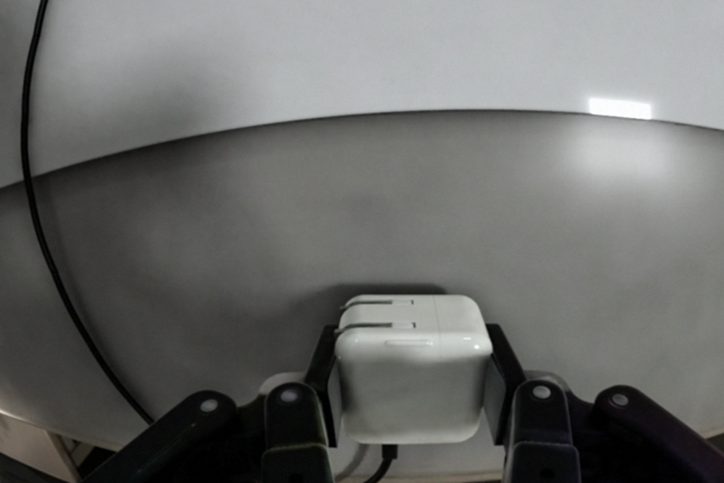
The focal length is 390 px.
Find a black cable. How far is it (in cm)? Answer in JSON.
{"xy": [94, 348], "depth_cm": 14.3}
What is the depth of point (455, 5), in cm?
10.1
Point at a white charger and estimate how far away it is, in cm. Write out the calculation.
Position in the image: (415, 345)
Edges: (338, 369), (487, 369)
Apparent size = 487 − 338 = 149 px
Real size ≈ 4.2 cm
Distance from the camera = focal length × real size / apparent size = 390 × 4.2 / 149 = 11.0 cm
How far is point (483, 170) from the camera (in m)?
0.124
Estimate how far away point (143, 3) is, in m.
0.096
